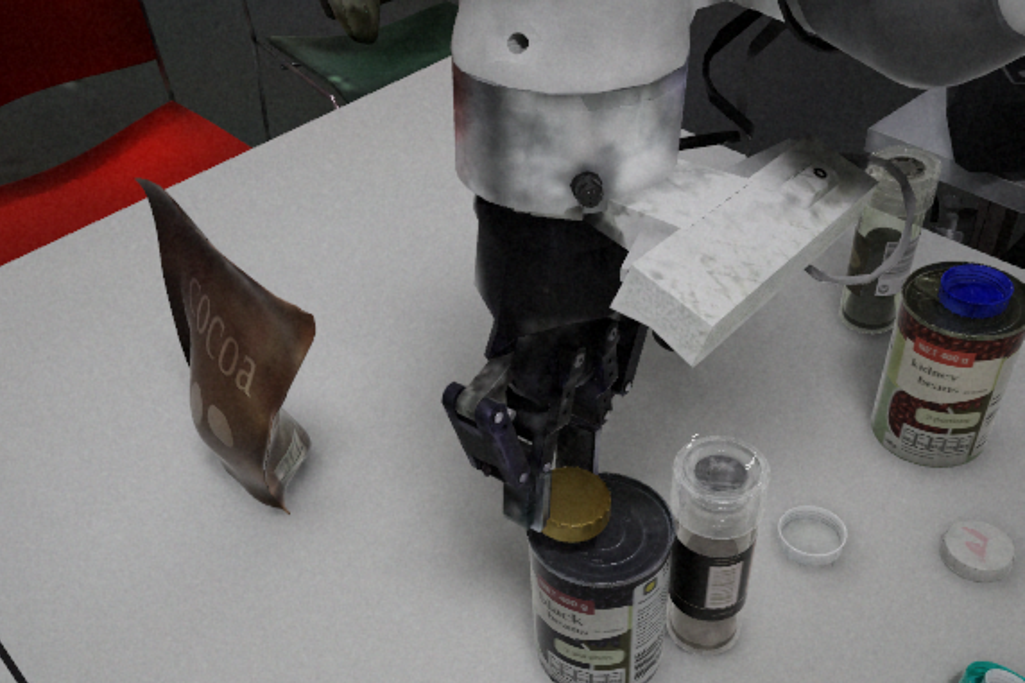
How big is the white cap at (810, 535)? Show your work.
True size ~ 4.0 cm
Endpoints: (778, 529), (845, 542)
Size in the image = sqrt((845 - 778)**2 + (542 - 529)**2) = 68 px
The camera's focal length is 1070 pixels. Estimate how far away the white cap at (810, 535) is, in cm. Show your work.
Distance from the camera = focal length * true size / size in the image = 1070 * 4.0 / 68 = 62.9 cm
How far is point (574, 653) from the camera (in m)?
0.565
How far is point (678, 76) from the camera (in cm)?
37.9
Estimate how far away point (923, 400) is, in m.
0.660
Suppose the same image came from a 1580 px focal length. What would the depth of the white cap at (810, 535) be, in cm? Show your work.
Distance from the camera = focal length * true size / size in the image = 1580 * 4.0 / 68 = 92.9 cm
